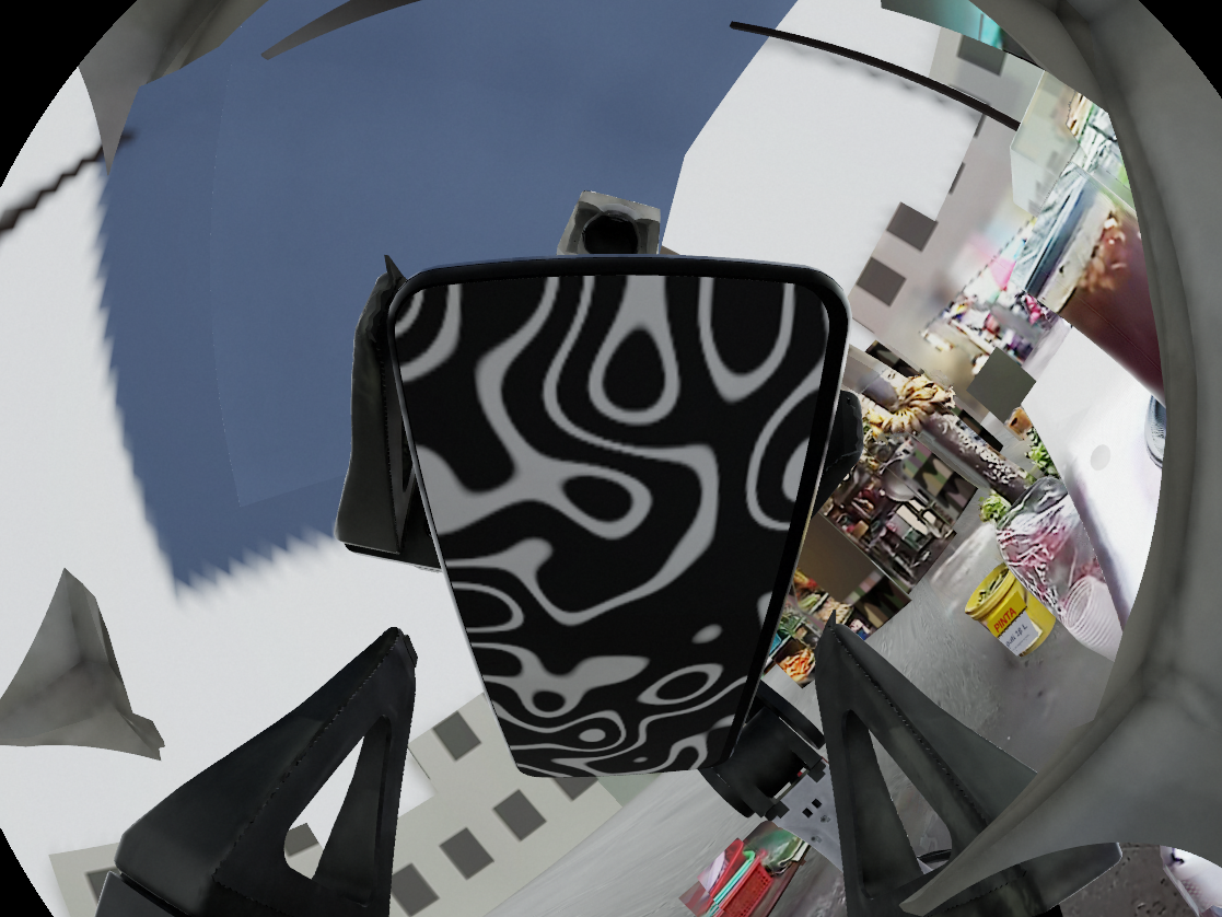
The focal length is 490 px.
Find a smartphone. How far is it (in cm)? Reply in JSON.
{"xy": [566, 417], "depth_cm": 7.3}
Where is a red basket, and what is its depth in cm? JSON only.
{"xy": [732, 874], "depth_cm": 120.2}
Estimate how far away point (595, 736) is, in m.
0.13
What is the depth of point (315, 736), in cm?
6.0
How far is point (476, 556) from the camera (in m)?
0.09
